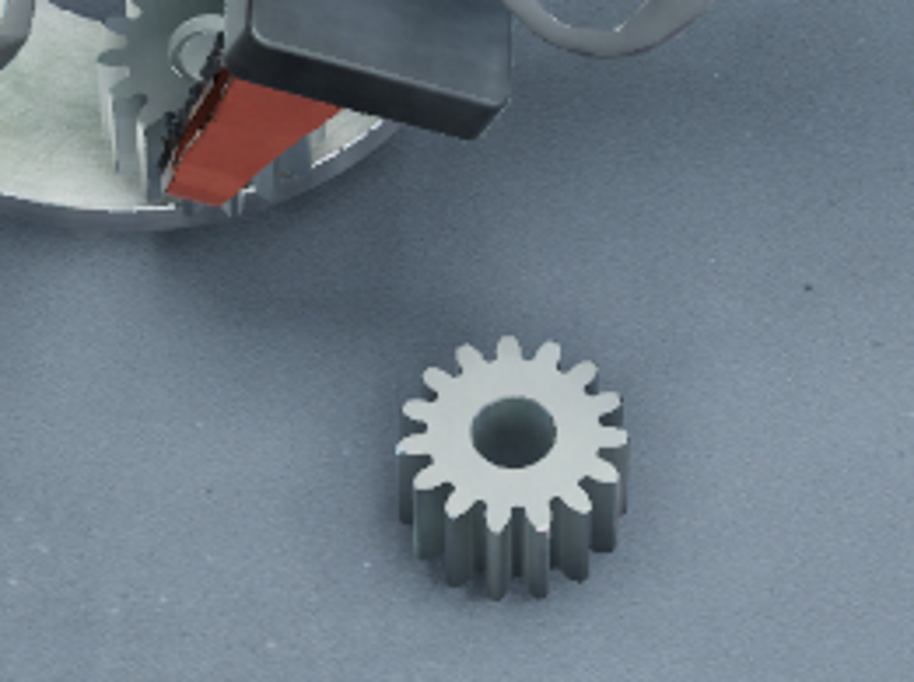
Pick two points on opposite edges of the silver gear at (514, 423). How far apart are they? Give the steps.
Actual size ≈ 4.4 cm
Opposite edges: (514, 335), (514, 577)
Size in pixels = 577 - 335 = 242 px
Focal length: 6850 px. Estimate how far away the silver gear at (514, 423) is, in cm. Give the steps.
Depth = focal length × actual size / size in pixels = 6850 × 4.4 / 242 = 124.5 cm
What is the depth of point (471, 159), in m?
1.309
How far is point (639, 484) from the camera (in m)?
1.266
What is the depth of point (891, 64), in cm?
132.2
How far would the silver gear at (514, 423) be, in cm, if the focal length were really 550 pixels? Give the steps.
Depth = focal length × actual size / size in pixels = 550 × 4.4 / 242 = 10.0 cm
